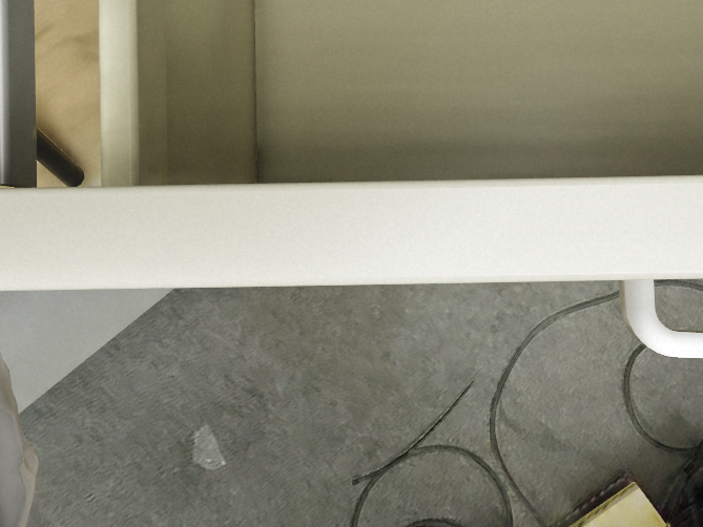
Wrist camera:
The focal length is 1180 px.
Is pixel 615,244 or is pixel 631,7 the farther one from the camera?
pixel 631,7
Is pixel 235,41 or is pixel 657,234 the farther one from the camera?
pixel 235,41
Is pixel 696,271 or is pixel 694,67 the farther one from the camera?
pixel 694,67
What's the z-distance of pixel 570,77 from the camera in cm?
40.1
